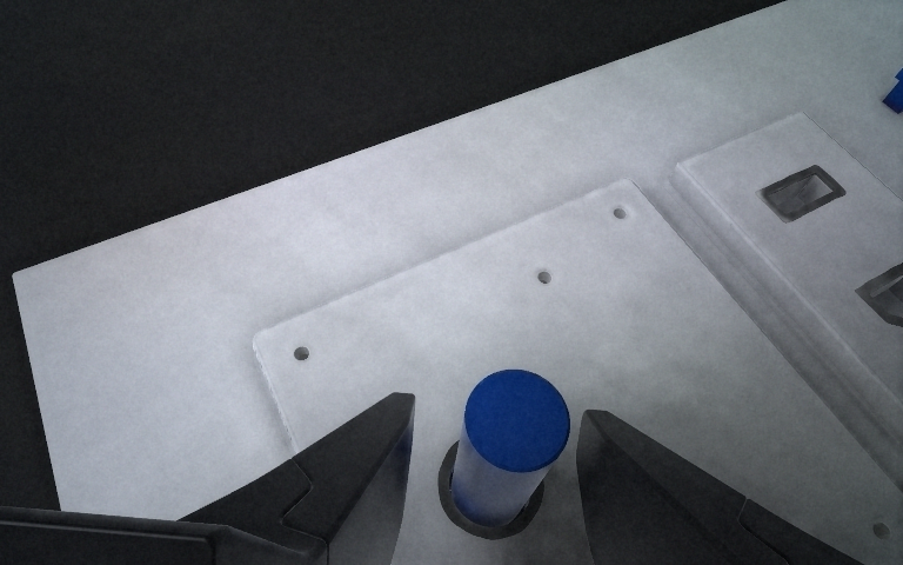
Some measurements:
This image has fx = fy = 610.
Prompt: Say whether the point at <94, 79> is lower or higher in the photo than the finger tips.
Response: In the photo, the point at <94, 79> appears higher than the finger tips.

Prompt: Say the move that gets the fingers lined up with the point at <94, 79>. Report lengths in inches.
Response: Shift it 5.1 in to the left and 2.5 in up.

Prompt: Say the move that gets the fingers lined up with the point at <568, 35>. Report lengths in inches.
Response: Shift it 1.3 in to the right and 3.2 in up.

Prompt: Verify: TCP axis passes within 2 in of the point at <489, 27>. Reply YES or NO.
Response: NO

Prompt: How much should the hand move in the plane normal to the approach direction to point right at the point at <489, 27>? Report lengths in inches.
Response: Aligning the claw with the point at <489, 27> in the tool frame takes 0.1 in to the right and 3.3 in up.

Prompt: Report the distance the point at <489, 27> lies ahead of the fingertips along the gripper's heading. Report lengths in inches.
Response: Looks like 5.8 in.

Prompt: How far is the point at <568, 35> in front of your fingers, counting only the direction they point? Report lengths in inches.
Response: 5.8 in in the pointing direction.

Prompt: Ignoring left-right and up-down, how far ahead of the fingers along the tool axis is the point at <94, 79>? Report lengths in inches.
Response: Approx. 4.5 in.

